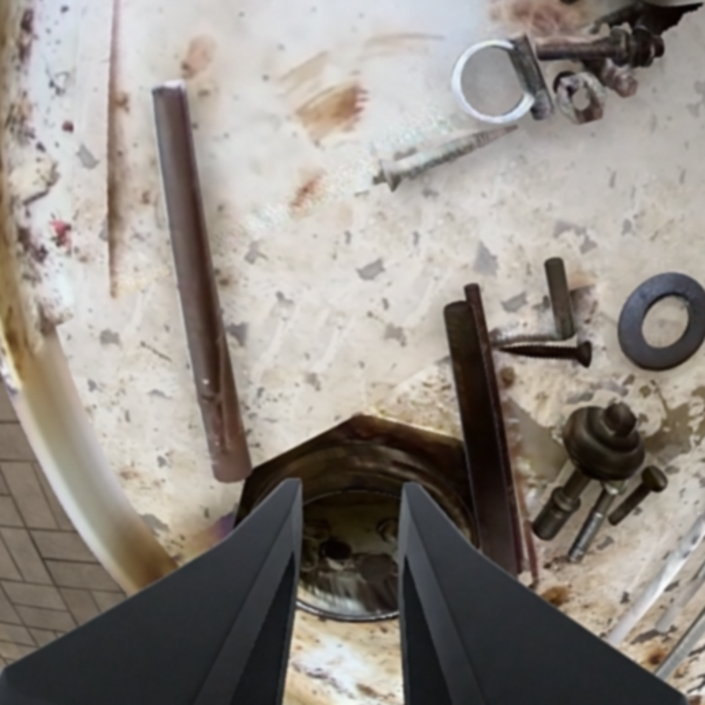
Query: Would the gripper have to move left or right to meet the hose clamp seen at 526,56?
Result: right
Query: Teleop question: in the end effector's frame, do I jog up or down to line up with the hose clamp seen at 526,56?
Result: up
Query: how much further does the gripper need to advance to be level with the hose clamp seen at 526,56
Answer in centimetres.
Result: 4.2 centimetres
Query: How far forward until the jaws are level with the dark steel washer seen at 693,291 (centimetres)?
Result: 4.8 centimetres
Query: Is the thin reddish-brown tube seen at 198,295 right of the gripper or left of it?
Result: left
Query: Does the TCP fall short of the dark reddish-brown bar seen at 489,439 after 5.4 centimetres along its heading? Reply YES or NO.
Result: NO
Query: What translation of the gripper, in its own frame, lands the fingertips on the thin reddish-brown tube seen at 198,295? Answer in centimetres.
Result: 3.9 centimetres left; 2.8 centimetres up; 4.2 centimetres forward
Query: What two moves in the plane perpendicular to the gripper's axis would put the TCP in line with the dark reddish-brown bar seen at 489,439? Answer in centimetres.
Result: 3.6 centimetres right; 1.2 centimetres down
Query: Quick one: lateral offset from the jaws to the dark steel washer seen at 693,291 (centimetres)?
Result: 9.2 centimetres right
